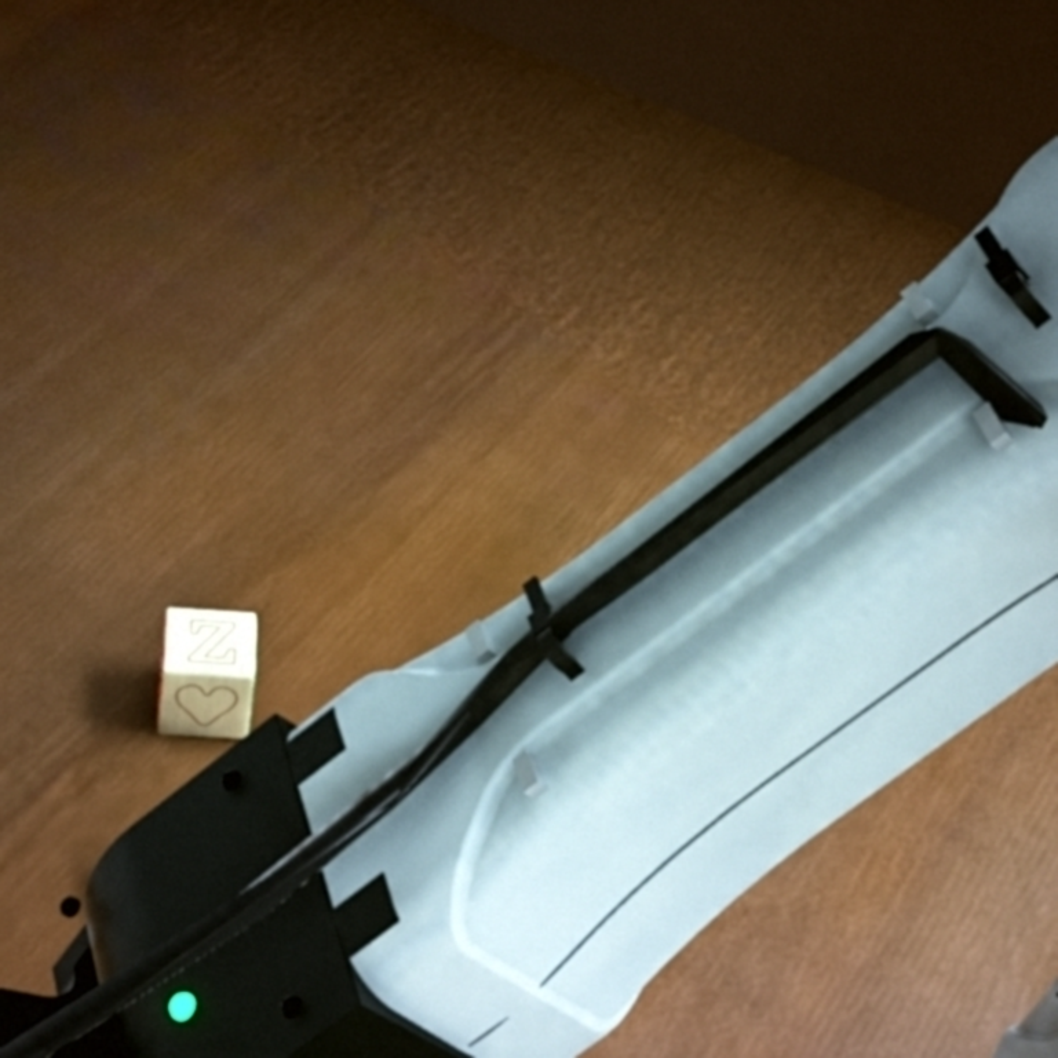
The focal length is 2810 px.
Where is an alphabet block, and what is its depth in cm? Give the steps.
Position in the image: (223, 688)
Opposite edges: (204, 735), (211, 610)
Apparent size = √((211 - 204)² + (735 - 610)²) = 125 px
True size ≈ 4.1 cm
Depth = focal length · true size / apparent size = 2810 · 4.1 / 125 = 92.2 cm
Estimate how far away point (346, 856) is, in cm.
46.9
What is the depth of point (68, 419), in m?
1.030
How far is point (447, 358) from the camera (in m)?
1.089
